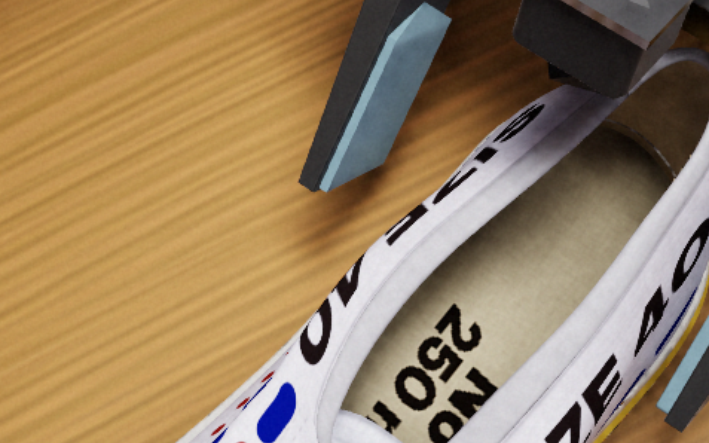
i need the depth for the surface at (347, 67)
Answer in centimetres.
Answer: 39.0
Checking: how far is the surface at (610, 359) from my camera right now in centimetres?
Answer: 36.0
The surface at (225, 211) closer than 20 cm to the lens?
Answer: no
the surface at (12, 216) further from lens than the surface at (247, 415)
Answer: yes
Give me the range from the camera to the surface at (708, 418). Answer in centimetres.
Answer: 41.5
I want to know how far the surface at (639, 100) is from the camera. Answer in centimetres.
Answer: 40.1
